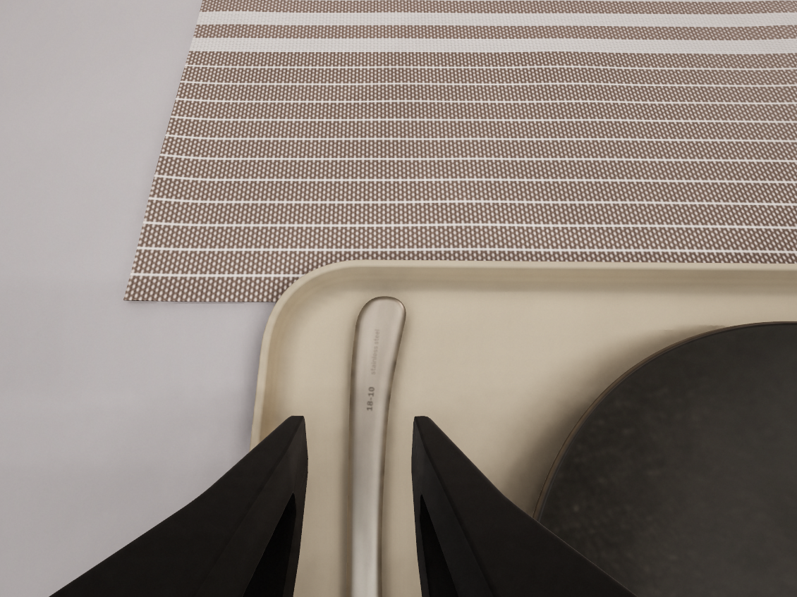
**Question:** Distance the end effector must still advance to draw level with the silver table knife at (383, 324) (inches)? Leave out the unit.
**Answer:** 2.9

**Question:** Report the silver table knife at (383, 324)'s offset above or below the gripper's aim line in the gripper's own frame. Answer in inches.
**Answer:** 0.4 down

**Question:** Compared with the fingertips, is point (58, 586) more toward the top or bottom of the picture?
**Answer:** Bottom

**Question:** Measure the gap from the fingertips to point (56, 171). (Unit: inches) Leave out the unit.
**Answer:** 8.3

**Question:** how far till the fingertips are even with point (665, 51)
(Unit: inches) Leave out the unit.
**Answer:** 8.1

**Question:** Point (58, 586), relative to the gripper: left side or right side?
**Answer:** left

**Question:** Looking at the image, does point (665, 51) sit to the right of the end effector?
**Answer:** Yes

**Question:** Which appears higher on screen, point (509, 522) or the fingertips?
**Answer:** The fingertips

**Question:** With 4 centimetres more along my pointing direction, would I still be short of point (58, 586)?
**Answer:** No

